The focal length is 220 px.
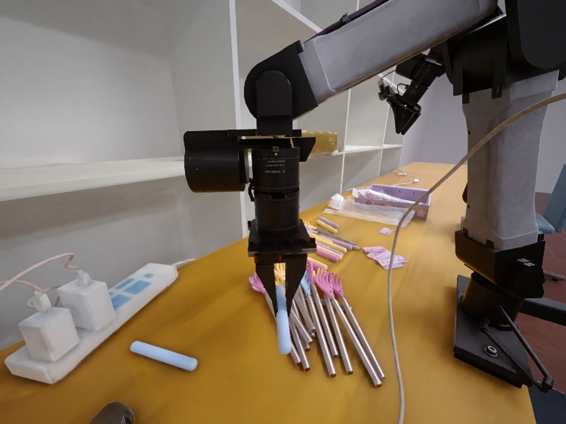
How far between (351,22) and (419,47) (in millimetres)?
71

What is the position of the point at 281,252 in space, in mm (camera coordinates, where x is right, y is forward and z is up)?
(-1, 246, -45)

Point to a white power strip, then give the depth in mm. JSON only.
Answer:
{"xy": [133, 300], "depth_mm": 370}

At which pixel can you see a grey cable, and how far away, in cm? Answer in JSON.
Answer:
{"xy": [402, 414], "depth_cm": 21.4}

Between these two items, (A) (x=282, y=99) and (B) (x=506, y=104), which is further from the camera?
(B) (x=506, y=104)

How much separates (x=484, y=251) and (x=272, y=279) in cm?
28.5

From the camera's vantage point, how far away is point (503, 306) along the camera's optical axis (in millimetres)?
311

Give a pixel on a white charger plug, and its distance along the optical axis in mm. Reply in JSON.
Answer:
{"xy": [87, 293], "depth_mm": 290}

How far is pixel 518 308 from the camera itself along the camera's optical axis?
0.311m

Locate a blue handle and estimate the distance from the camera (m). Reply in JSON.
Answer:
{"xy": [285, 336], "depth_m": 0.236}

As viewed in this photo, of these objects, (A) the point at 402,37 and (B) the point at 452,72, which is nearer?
(A) the point at 402,37

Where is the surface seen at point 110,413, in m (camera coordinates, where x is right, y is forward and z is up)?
(-0.175, 0.223, -0.205)

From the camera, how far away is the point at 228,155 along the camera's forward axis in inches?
9.33

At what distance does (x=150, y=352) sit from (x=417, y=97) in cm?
94.6

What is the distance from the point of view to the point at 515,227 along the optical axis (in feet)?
0.883

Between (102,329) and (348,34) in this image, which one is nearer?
(348,34)

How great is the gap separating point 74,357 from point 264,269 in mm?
283

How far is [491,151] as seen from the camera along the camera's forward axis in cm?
25.2

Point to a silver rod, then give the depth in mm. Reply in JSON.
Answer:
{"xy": [309, 324], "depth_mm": 325}

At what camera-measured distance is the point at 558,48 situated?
0.195 m

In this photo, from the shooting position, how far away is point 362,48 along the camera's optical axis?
0.686 feet

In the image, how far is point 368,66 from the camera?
0.705 feet
